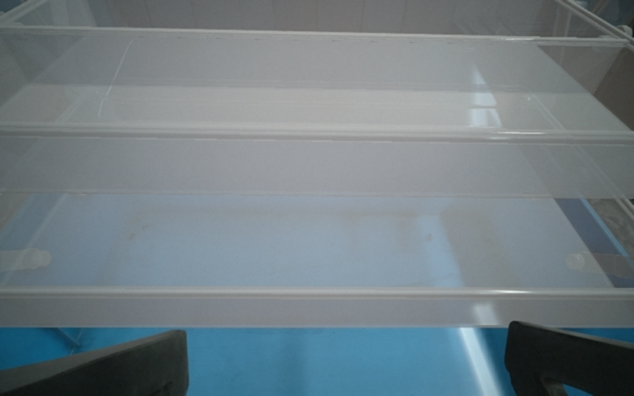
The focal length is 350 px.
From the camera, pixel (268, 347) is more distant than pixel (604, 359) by 12.3cm.
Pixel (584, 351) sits 6.6cm from the camera.
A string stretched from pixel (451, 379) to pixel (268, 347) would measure 9.4cm.
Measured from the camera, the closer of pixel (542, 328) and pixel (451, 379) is pixel (542, 328).
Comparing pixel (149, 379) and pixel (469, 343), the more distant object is pixel (469, 343).
